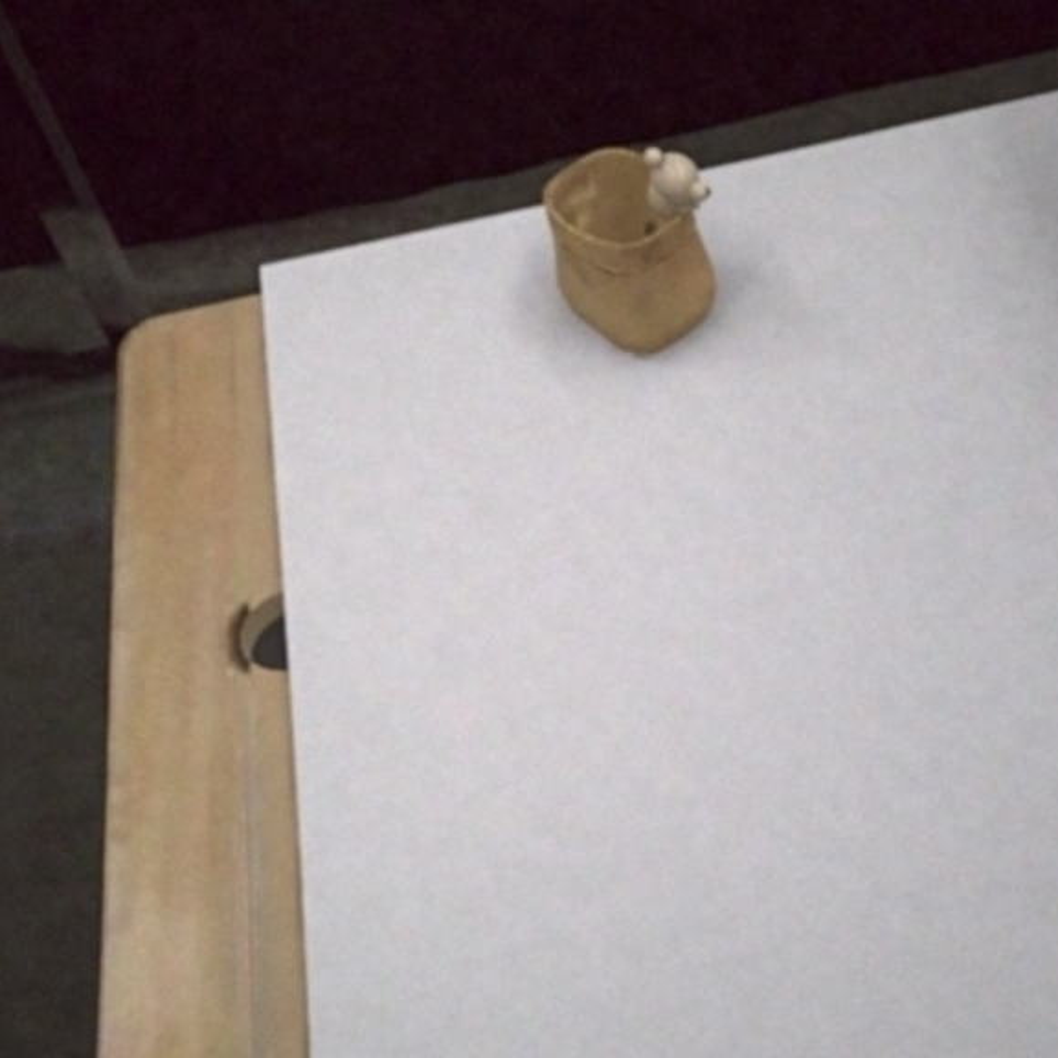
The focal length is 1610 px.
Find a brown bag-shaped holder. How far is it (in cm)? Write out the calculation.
Location: (601, 254)
Endpoints: (623, 150), (639, 352)
Apparent size = √((639 − 623)² + (352 − 150)²) = 203 px
Real size ≈ 10.5 cm
Depth = focal length × real size ÷ apparent size = 1610 × 10.5 ÷ 203 = 83.3 cm
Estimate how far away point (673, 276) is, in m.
0.821
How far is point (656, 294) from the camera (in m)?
0.822
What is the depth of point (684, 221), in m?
0.806
